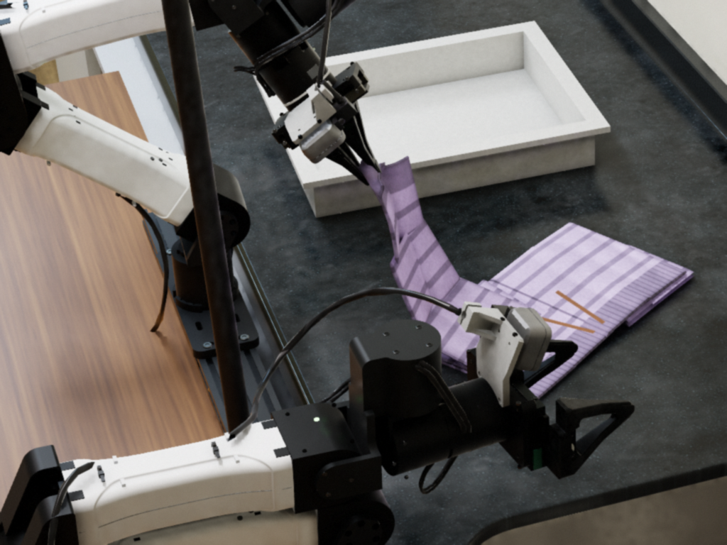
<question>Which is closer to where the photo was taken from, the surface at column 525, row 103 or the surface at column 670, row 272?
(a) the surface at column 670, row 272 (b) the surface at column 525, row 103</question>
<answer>a</answer>
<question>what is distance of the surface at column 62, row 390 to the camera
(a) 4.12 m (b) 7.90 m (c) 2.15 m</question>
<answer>c</answer>
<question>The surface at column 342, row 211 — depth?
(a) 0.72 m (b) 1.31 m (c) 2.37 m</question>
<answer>c</answer>
